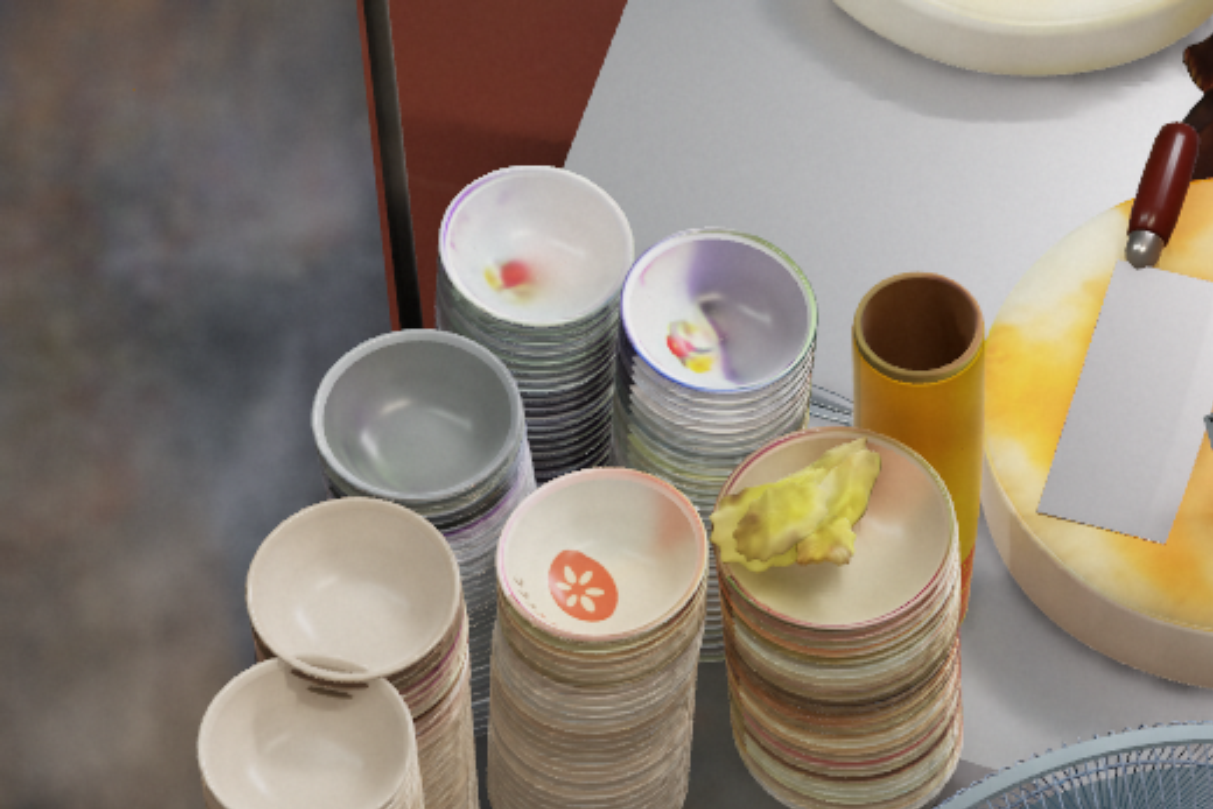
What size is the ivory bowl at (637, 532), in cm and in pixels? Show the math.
Physical size ≈ 13.2 cm
Edges: (497, 554), (706, 554)
Size in pixels = 706 - 497 = 209 px
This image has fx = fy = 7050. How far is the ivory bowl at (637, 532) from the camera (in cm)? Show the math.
Depth = focal length × physical size / size in pixels = 7050 × 13.2 / 209 = 445.3 cm
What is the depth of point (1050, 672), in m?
4.74
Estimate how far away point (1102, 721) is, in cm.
472.0
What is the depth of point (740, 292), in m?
4.53
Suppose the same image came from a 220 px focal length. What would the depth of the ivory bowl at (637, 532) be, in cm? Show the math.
Depth = focal length × physical size / size in pixels = 220 × 13.2 / 209 = 13.9 cm
